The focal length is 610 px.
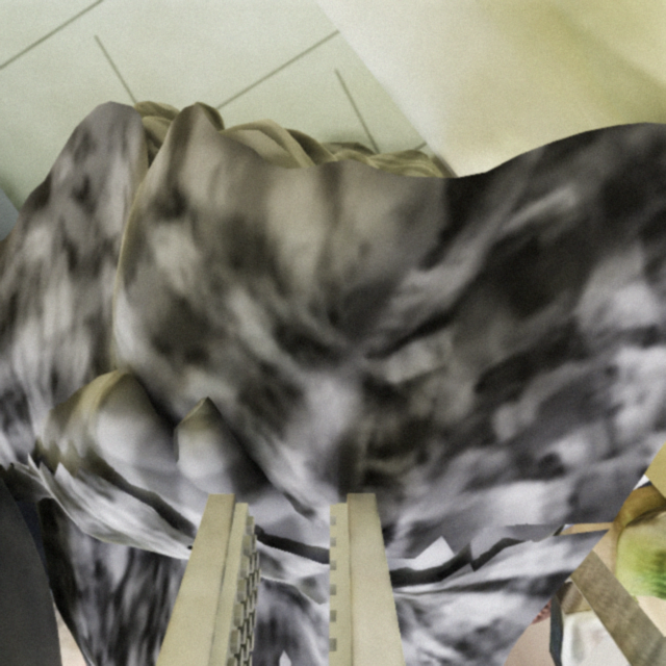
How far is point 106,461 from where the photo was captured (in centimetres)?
12.6

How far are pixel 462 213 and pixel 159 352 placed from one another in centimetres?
6.1

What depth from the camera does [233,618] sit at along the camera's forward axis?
0.091 meters

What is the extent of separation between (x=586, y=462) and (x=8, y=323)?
0.145 meters

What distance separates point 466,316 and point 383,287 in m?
0.019

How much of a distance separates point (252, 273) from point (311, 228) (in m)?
0.014

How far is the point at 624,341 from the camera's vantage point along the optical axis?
123mm

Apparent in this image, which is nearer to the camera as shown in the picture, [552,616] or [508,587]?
[508,587]

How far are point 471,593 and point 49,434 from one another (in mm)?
108

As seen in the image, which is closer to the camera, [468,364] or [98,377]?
[468,364]

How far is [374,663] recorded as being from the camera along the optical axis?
0.083 meters

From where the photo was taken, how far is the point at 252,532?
0.341 feet

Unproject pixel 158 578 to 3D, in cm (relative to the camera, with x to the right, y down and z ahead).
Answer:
(-5.3, 7.4, 18.6)

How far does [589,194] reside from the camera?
116mm

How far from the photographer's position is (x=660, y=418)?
0.127m

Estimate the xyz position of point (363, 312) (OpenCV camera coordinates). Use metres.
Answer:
(0.005, -0.003, 0.102)

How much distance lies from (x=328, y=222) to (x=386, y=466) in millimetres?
46

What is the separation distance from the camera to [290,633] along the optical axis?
17.3cm

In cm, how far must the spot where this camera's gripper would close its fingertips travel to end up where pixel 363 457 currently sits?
2.1

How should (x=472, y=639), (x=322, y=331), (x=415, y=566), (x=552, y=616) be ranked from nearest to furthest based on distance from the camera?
1. (x=322, y=331)
2. (x=415, y=566)
3. (x=472, y=639)
4. (x=552, y=616)

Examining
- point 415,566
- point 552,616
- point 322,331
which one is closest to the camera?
point 322,331

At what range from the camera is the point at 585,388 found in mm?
124

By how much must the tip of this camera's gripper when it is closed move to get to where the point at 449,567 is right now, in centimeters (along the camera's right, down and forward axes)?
(3.3, 1.4, 2.9)

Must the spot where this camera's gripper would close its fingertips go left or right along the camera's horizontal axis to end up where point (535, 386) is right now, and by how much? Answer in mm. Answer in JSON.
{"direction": "right", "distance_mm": 47}

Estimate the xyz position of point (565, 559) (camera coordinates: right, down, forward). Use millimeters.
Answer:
(55, 54, 145)

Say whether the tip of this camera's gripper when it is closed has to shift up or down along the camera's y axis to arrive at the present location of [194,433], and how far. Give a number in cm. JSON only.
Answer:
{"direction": "up", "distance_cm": 2.1}
